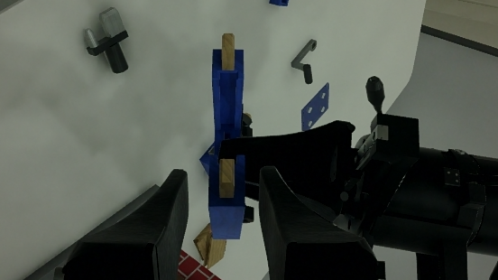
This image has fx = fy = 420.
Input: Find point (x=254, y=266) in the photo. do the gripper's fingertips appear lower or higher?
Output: Higher.
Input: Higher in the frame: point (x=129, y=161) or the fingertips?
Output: Point (x=129, y=161).
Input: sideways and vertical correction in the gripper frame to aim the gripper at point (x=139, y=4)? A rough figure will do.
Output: 6 centimeters left and 6 centimeters up.
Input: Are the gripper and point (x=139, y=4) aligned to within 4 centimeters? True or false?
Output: False.
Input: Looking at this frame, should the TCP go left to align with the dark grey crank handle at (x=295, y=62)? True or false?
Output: False.
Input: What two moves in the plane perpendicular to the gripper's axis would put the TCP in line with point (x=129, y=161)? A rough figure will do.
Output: 8 centimeters left and 7 centimeters down.
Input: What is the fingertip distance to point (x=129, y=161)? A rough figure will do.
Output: About 18 centimeters.
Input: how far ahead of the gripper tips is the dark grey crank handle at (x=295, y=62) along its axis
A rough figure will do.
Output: About 32 centimeters.
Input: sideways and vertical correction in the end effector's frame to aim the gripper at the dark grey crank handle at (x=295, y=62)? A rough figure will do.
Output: 8 centimeters right and 4 centimeters down.
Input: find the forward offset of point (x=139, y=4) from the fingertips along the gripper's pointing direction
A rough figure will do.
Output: About 15 centimeters.
